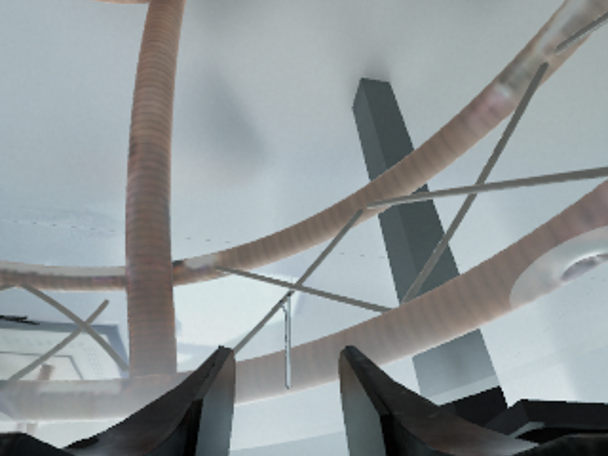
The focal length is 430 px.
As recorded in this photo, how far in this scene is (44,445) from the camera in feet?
0.107

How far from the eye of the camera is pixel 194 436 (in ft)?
0.261

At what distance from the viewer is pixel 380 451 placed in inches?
3.18

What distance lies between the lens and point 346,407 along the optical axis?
0.125 meters
